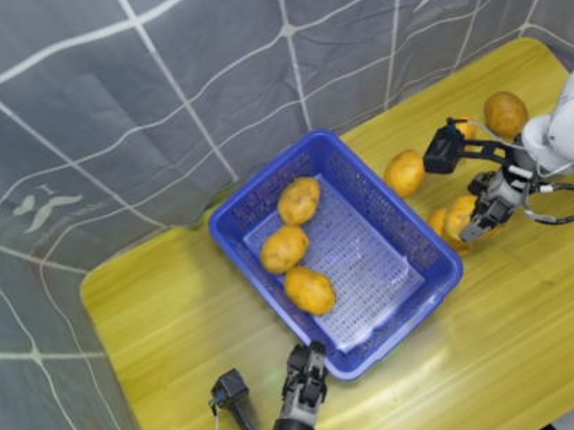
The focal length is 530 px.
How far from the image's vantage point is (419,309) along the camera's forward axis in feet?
2.565

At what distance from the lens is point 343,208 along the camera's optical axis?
37.36 inches

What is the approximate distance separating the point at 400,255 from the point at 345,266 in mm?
97

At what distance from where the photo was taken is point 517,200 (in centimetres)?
67.4

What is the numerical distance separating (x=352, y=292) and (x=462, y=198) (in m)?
0.248

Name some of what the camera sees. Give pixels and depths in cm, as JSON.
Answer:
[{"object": "blue plastic basket", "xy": [445, 273], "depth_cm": 83.0}, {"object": "yellow brown potato", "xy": [498, 118], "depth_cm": 92.1}]

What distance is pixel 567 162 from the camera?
59.4cm

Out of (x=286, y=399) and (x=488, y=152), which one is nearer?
(x=488, y=152)

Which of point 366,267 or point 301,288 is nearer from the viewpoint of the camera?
point 301,288

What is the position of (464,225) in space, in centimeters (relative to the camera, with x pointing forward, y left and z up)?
(75.6, -25.5, -1.5)

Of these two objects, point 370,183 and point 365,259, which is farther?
point 365,259

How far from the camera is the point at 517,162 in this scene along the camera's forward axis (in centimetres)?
64.4

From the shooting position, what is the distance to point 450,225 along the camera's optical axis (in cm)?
76.7

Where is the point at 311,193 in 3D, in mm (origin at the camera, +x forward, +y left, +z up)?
(898, -42, 37)

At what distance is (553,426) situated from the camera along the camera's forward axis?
1160 mm

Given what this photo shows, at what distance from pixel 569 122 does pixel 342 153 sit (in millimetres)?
379

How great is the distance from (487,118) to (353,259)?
1.151 feet

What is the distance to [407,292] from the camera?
896 millimetres
